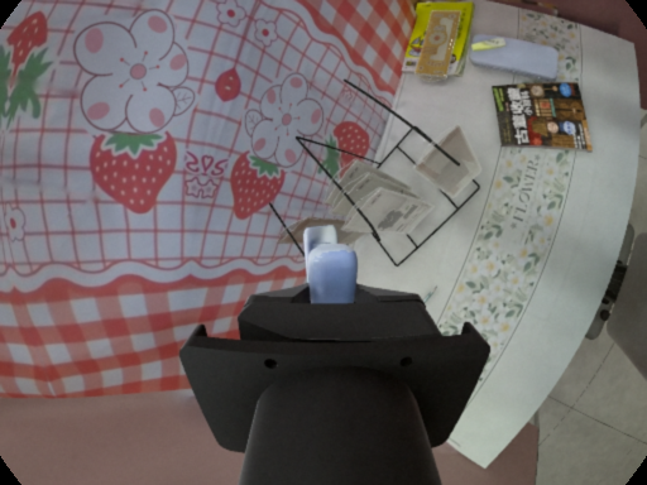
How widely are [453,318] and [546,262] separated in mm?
229

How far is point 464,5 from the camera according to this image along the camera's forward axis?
42.0cm

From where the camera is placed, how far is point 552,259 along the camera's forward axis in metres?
0.37

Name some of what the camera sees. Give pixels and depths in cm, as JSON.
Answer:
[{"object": "book", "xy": [540, 106], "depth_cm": 35.8}, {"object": "flat rectangular packet", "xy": [453, 145], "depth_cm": 29.6}, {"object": "orange ruler set packet", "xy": [447, 20], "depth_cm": 44.9}, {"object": "blue stapler", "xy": [321, 260], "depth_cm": 13.0}, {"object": "light blue pencil case", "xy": [533, 58], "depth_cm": 33.4}]

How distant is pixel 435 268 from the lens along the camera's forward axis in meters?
0.54

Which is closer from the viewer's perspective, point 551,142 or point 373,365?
point 373,365

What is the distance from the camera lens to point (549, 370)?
0.35 metres

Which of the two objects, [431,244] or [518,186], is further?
[431,244]

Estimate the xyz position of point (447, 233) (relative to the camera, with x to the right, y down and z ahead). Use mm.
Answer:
(261, -20, 518)

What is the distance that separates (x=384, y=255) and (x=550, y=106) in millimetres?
507

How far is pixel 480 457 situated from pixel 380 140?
81.6cm

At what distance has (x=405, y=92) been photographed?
57.0cm

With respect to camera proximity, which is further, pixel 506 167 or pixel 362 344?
pixel 506 167

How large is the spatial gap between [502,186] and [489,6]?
48.9 centimetres

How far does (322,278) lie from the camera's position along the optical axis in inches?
5.28

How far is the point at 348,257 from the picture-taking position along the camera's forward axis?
0.13 meters

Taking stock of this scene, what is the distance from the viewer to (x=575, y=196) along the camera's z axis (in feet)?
1.11

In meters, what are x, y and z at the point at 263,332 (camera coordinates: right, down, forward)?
(-0.021, 0.031, 0.086)
